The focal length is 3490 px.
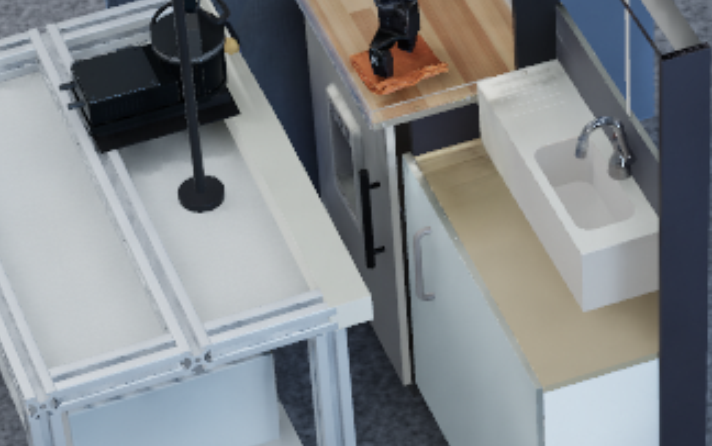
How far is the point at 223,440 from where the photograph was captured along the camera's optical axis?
448.6cm

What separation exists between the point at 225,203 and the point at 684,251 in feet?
2.08

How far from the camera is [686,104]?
13.001 ft

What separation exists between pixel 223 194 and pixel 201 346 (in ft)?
0.99

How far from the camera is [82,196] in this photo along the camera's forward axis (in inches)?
175.05

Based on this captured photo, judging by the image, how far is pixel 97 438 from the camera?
440.3cm

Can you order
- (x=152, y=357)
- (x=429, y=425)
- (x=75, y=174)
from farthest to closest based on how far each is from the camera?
(x=429, y=425) > (x=75, y=174) > (x=152, y=357)

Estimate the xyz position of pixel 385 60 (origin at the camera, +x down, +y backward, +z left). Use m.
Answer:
(-0.208, -4.459, -0.038)

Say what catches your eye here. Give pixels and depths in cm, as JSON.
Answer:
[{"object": "orange towel", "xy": [416, 60], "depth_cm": 452.1}, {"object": "cupboard door", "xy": [460, 392], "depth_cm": 457.7}]

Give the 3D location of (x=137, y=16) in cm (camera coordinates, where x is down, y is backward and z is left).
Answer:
(-27.5, -464.2, 29.1)

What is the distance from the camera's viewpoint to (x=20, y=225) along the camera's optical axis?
4.41 metres

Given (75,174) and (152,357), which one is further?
(75,174)

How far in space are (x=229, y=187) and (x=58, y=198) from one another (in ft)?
0.72

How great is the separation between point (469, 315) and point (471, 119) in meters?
0.27

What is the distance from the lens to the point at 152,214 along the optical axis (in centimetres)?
441.4

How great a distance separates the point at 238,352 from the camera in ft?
13.80

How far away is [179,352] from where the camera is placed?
4.17 m

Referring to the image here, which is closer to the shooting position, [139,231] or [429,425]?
[139,231]
